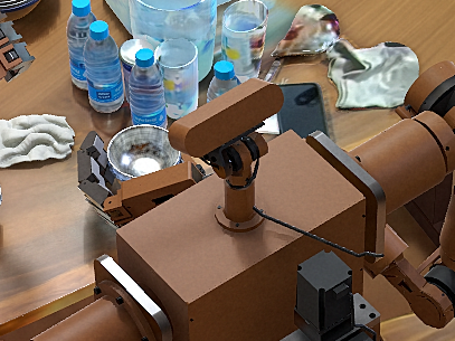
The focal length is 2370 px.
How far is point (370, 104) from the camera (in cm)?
396.4
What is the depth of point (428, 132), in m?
3.276
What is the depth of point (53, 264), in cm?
378.3
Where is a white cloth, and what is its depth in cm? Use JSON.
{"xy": [25, 143], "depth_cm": 392.9}
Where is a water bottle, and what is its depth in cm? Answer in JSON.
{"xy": [97, 65], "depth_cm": 391.2}
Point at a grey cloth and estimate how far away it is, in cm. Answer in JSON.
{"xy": [367, 75], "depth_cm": 399.9}
